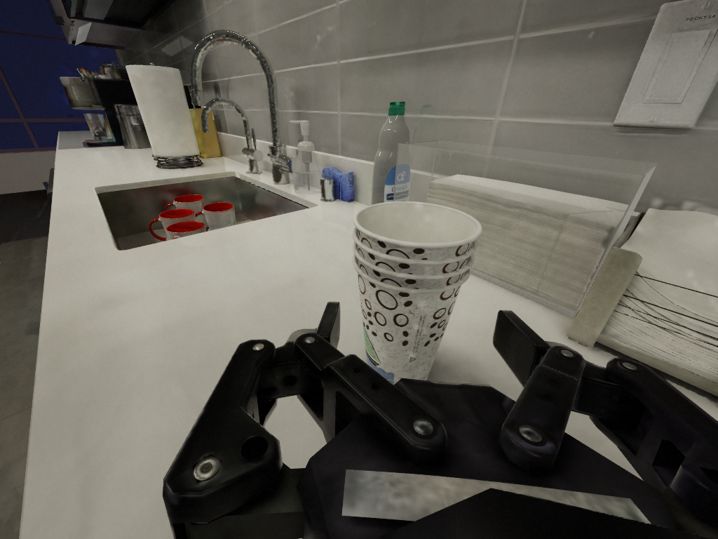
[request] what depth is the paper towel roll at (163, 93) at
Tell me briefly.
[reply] 0.972 m.
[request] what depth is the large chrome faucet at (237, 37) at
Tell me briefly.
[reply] 0.723 m.
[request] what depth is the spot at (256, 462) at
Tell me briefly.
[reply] 0.064 m.
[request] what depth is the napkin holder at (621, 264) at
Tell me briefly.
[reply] 0.254 m.
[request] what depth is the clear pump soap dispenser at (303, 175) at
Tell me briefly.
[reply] 0.771 m.
